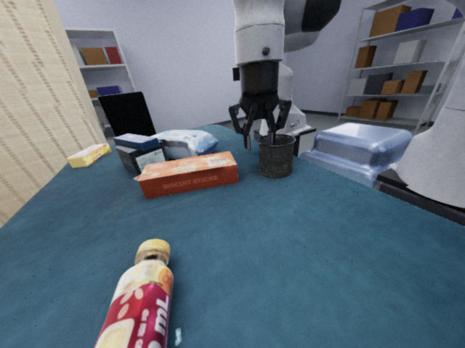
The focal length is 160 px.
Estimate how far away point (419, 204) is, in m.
0.297
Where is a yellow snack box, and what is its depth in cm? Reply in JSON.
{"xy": [77, 162], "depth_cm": 57.8}
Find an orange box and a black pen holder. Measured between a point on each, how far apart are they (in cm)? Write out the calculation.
Orange box: pixel (217, 167), depth ≈ 36.9 cm
Black pen holder: pixel (273, 169), depth ≈ 38.7 cm
Offset across the image ≈ 13.2 cm
Depth offset = 38.7 - 36.9 = 1.8 cm
Total distance = √(offset across the image² + depth offset²) = √(13.2² + 1.8²) = 13.3 cm
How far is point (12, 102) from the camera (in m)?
0.614
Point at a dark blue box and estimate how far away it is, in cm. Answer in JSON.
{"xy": [123, 139], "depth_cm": 46.8}
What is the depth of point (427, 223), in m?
0.247
